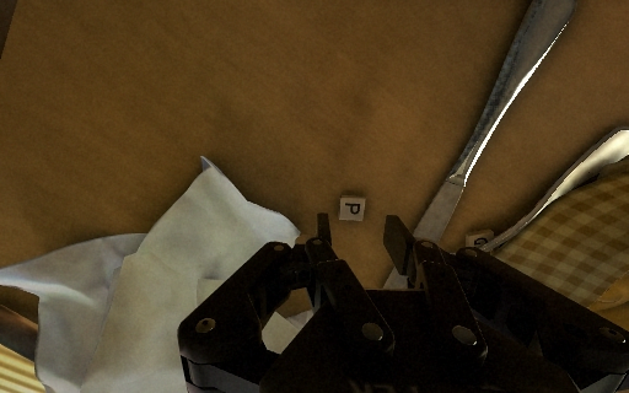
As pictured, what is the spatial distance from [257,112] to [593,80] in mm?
221

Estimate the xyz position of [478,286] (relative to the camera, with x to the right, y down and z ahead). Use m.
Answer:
(0.080, 0.044, 0.122)

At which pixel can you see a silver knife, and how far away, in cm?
(554,12), 14.4 cm

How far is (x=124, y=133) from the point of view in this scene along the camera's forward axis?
0.175 meters

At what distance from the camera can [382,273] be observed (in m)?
0.215

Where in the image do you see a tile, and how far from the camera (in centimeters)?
[350,208], 18.9 centimeters

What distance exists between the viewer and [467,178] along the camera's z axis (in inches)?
7.33

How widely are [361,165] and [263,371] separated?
5.59 inches

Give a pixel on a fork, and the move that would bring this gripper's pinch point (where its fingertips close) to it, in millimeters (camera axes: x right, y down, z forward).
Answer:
(619, 138), offset (180, -60, 1)

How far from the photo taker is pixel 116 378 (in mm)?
126

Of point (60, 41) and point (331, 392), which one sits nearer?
point (331, 392)

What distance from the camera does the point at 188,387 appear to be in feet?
0.253

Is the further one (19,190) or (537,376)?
(19,190)

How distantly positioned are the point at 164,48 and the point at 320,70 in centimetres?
9.8

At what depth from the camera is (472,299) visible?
4.74 inches

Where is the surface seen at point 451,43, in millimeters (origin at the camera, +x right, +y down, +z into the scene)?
(85, -95, 156)

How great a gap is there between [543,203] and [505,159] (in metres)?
0.043

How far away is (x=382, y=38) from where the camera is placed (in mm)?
155

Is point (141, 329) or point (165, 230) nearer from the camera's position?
point (141, 329)

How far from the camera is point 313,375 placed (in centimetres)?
6.3
